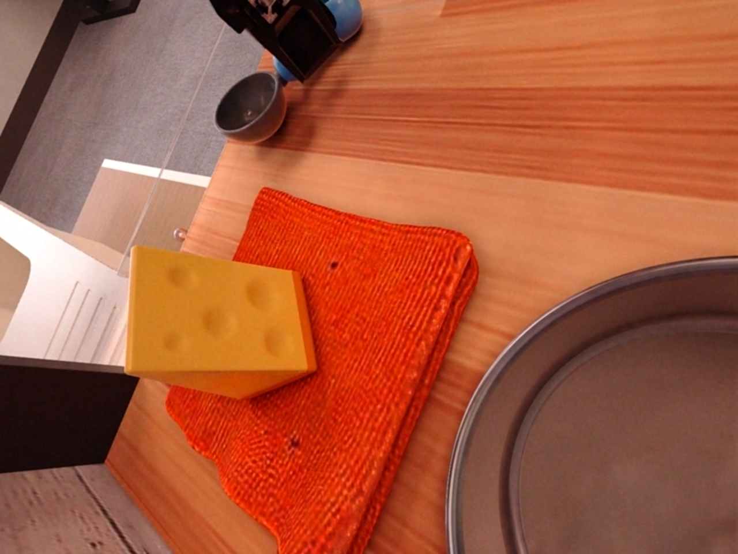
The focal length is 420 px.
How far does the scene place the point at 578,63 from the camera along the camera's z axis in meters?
0.129

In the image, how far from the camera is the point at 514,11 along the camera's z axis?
0.481 feet

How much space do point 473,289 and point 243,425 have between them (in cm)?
9.5

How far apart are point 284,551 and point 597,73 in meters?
0.166

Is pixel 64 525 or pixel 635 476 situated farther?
pixel 64 525

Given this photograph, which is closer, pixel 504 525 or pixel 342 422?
pixel 504 525

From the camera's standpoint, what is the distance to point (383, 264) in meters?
0.138

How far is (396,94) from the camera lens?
165 millimetres

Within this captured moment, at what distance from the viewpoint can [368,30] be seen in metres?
0.185

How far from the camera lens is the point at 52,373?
6.87 inches

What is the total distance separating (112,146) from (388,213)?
1.918 metres

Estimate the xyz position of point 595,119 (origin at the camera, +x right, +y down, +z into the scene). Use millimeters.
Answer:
(66, -46, 121)

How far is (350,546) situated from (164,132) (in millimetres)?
1647

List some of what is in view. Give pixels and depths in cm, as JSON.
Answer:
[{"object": "yellow cheese", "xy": [225, 346], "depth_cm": 12.2}]

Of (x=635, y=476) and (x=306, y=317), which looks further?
(x=306, y=317)

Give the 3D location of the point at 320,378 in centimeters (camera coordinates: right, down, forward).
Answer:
(-1.6, 3.4, 14.0)

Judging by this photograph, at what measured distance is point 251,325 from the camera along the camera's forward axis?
13.1 centimetres

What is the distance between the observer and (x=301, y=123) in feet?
0.630
